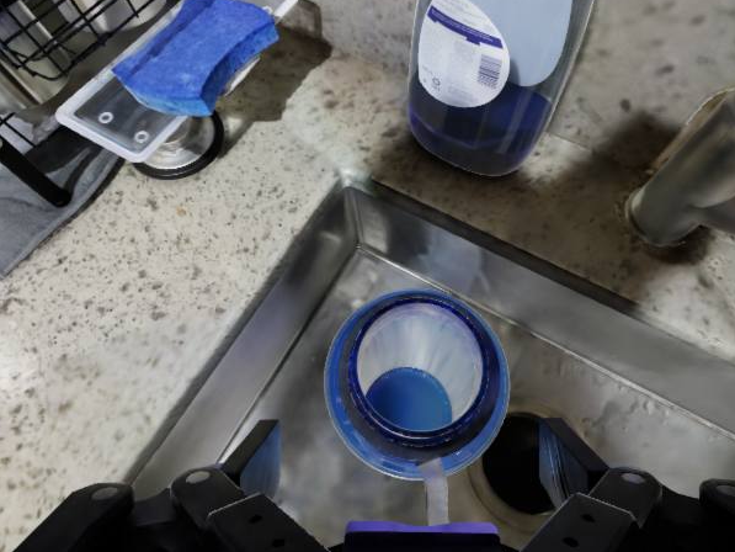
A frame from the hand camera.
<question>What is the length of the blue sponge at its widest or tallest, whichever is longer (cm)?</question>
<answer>It measures roughly 11.1 centimeters.</answer>
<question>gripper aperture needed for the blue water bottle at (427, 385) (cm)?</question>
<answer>I'd estimate 9.0 centimeters.</answer>
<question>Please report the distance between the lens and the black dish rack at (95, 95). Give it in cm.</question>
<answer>The depth is 32.2 centimeters.</answer>
